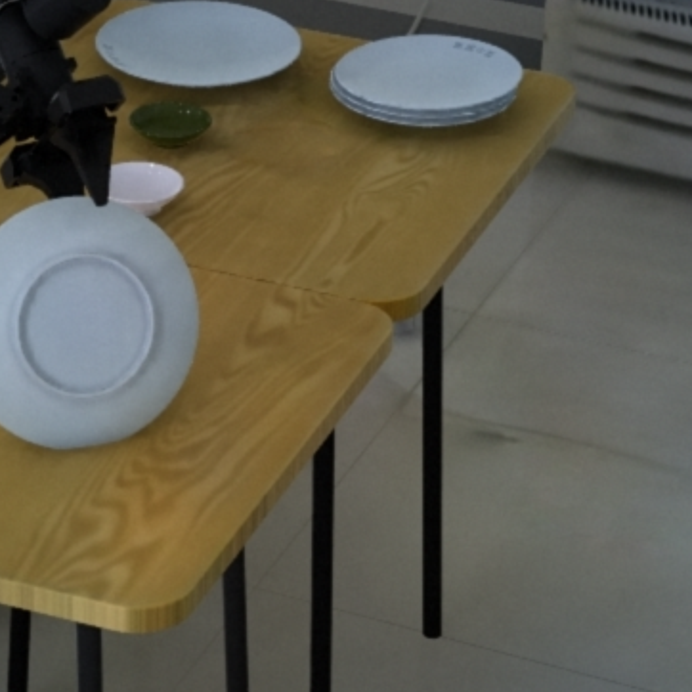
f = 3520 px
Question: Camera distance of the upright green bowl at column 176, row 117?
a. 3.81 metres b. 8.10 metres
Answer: a

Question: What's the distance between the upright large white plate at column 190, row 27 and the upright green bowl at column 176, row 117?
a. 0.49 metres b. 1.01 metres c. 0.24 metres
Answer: c

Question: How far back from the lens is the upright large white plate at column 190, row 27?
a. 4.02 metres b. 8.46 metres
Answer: a

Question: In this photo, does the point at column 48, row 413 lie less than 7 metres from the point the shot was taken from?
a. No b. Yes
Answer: b

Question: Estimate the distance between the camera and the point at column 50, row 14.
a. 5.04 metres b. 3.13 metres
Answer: b

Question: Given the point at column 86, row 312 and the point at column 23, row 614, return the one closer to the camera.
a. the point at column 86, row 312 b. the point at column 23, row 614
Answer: a

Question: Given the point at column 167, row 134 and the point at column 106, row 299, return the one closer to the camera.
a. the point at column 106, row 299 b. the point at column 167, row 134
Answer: a

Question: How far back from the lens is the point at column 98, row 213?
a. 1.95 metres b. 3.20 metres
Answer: b

